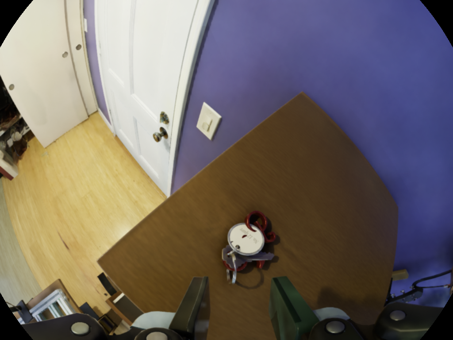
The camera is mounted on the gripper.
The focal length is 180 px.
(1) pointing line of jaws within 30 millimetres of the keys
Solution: yep
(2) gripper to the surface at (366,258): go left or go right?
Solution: right
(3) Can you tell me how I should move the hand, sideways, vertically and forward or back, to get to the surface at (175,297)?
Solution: left by 43 millimetres, then down by 34 millimetres, then forward by 43 millimetres
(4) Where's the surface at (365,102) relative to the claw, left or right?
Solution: right
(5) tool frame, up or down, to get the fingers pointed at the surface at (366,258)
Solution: down
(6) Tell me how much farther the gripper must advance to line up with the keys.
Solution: 71 millimetres
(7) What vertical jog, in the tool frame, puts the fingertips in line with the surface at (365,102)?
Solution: up by 207 millimetres
